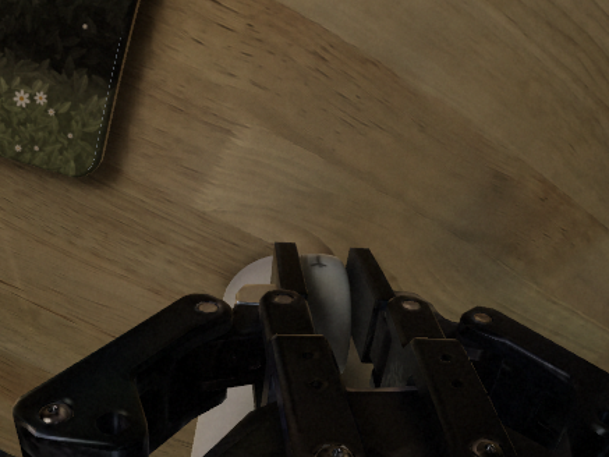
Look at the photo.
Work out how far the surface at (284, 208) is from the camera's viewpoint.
In camera coordinates, the surface at (284, 208) has a depth of 24.6 centimetres.
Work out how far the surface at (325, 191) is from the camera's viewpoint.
In camera coordinates, the surface at (325, 191) has a depth of 24.4 centimetres.
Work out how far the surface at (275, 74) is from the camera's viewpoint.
In camera coordinates, the surface at (275, 74) has a depth of 21.4 centimetres.
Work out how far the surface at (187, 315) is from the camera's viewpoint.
In camera coordinates, the surface at (187, 315) has a depth of 11.2 centimetres.
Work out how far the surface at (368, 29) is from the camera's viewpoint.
In camera coordinates, the surface at (368, 29) has a depth of 20.8 centimetres.
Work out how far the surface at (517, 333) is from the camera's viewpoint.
In camera coordinates, the surface at (517, 333) has a depth of 12.1 centimetres.
